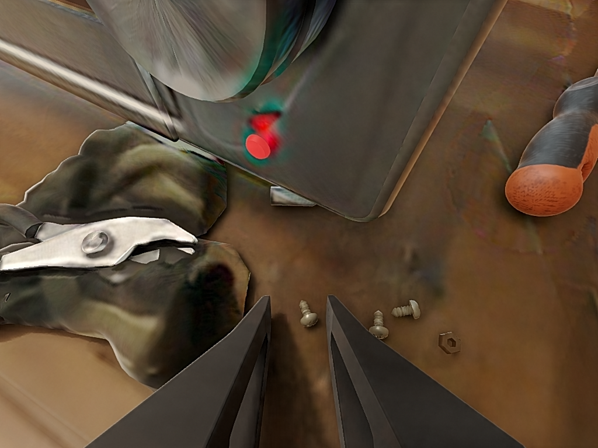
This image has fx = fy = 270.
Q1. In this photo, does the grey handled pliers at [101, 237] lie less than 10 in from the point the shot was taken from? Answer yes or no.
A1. yes

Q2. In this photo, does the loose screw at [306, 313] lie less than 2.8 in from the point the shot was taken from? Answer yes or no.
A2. no

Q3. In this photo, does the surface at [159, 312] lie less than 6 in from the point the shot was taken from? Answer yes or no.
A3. yes

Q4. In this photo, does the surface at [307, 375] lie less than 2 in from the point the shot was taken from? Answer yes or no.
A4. no

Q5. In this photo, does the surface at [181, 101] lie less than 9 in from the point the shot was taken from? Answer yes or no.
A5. yes

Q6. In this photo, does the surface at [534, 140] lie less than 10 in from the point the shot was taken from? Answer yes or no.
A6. yes

